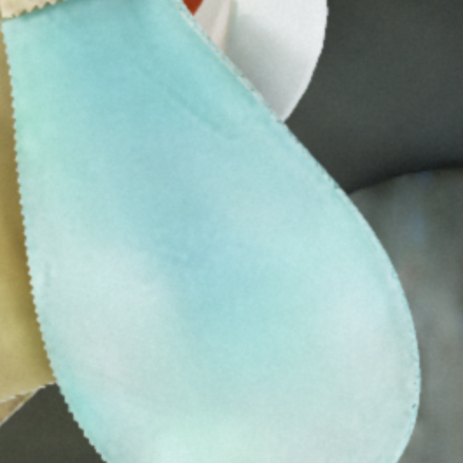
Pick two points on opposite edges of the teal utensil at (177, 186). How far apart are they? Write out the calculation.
Real size ~ 4.5 cm
Opposite edges: (24, 217), (316, 159)
Size in the image = sqrt((316 - 24)**2 + (217 - 159)**2) = 298 px
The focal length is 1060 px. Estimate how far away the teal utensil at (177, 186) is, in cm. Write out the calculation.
Distance = focal length * real size / size in the image = 1060 * 4.5 / 298 = 16.0 cm
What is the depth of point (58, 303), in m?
0.16
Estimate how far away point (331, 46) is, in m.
0.29
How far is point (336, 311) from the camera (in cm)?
16.4
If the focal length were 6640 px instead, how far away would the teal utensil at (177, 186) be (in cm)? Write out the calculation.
Distance = focal length * real size / size in the image = 6640 * 4.5 / 298 = 100.3 cm
